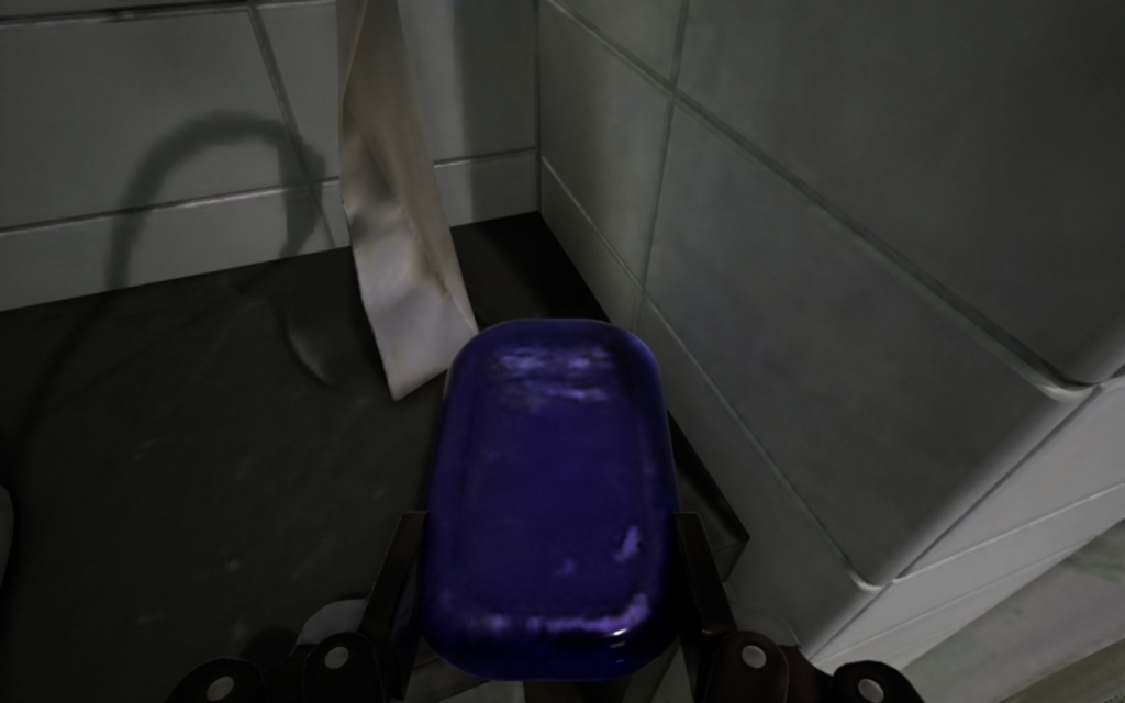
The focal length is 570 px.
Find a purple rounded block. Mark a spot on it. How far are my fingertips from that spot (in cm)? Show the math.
Where the fingertips would meet: at (550, 525), depth ≈ 15.4 cm
Purple rounded block: at (527, 516), depth ≈ 14.3 cm
Ahead = object depth − fingertip depth = 14.3 − 15.4 = -1.1 cm
Right of the fingertips ≈ -0.6 cm
Down from the fingertips ≈ -0.5 cm
Distance = √(ahead² + right² + down²) = √((-1.1)² + (-0.6)² + (-0.5)²) = 1.3 cm
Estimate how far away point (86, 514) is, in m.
0.186
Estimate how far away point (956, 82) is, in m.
0.090
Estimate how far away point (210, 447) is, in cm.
20.5
